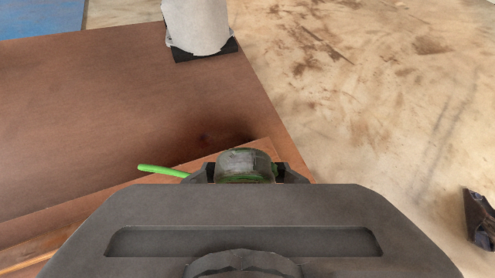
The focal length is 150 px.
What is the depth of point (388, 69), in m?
0.567
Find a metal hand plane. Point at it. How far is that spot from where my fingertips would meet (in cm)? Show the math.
Where the fingertips would meet: pixel (245, 167), depth ≈ 17.1 cm
Metal hand plane: pixel (483, 237), depth ≈ 32.2 cm
Ahead = object depth - fingertip depth = 32.2 - 17.1 = 15.1 cm
Right of the fingertips ≈ 52.2 cm
Down from the fingertips ≈ 18.5 cm
Distance = √(ahead² + right² + down²) = √(15.1² + 52.2² + 18.5²) = 57.4 cm
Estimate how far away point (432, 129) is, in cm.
45.0
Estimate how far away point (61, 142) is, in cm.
27.2
